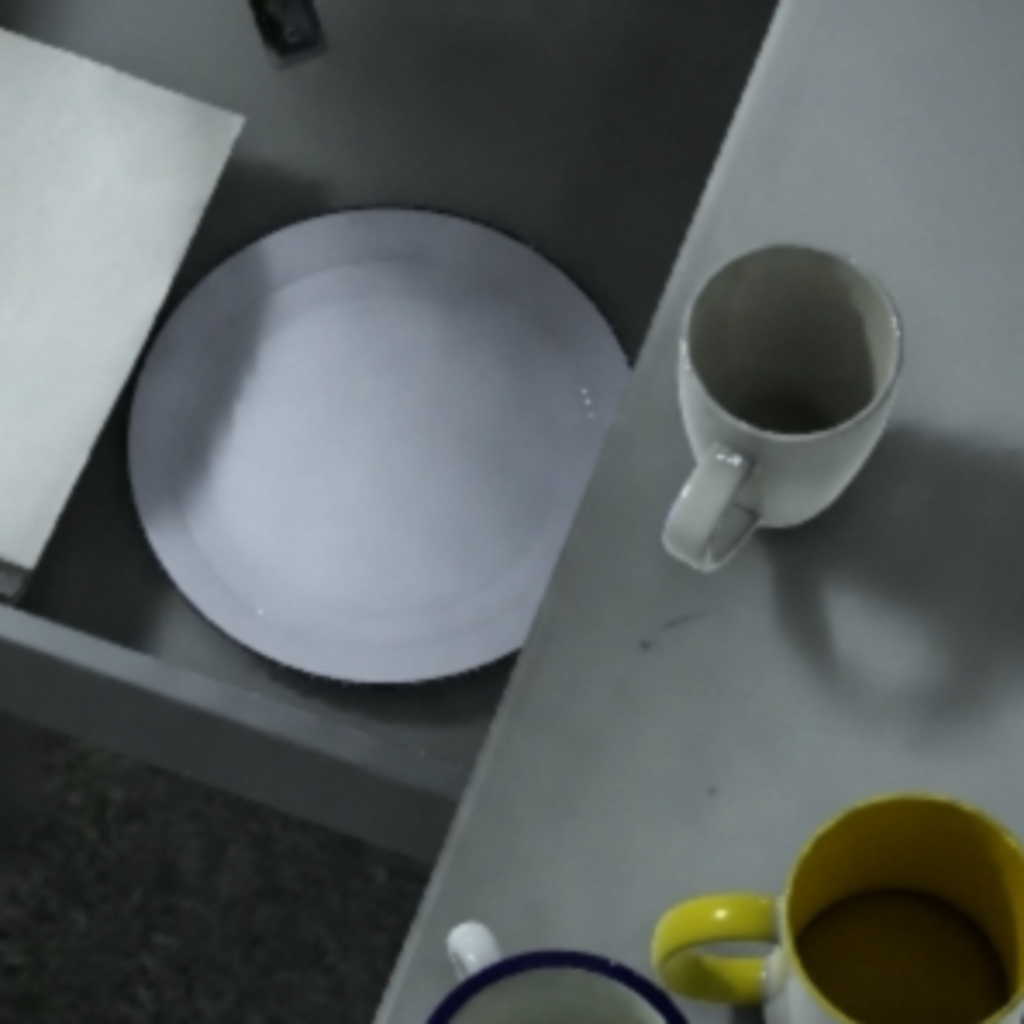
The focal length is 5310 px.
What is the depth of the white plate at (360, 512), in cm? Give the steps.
Real size ≈ 19.4 cm
Edge pixels: (269, 661), (449, 210)
Apparent size = √((449 − 269)² + (661 − 210)²) = 486 px
Depth = focal length × real size / apparent size = 5310 × 19.4 / 486 = 212.0 cm
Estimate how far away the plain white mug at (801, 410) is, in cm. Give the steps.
Real size ≈ 6.6 cm
Edge pixels: (679, 399), (886, 418)
Apparent size = √((886 − 679)² + (418 − 399)²) = 208 px
Depth = focal length × real size / apparent size = 5310 × 6.6 / 208 = 168.5 cm
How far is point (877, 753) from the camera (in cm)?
175.4
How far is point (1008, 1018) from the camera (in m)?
1.630
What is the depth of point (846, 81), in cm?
184.0
